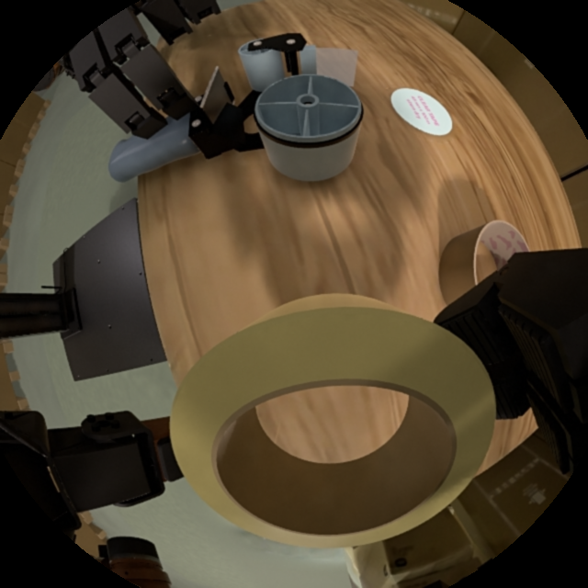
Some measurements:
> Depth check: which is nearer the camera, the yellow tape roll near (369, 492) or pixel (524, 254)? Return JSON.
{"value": "pixel (524, 254)"}
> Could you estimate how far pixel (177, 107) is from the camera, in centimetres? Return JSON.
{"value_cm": 11.9}
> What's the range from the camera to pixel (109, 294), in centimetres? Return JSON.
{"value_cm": 57.7}
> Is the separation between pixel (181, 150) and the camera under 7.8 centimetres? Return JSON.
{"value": false}
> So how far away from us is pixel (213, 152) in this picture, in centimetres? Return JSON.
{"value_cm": 17.1}
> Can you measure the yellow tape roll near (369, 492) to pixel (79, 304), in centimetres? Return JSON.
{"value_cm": 98.8}
